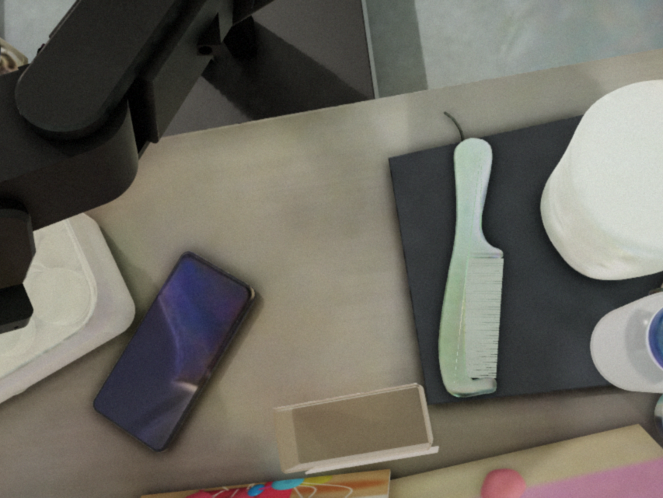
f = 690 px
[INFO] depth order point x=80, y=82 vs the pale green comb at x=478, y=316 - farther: pale green comb at x=478, y=316
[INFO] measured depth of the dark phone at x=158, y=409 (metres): 0.562
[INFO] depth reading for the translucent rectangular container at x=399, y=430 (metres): 0.533
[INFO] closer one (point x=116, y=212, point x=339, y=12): point x=116, y=212
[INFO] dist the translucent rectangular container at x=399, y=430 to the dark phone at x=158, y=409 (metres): 0.195
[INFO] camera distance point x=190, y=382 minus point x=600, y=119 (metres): 0.156
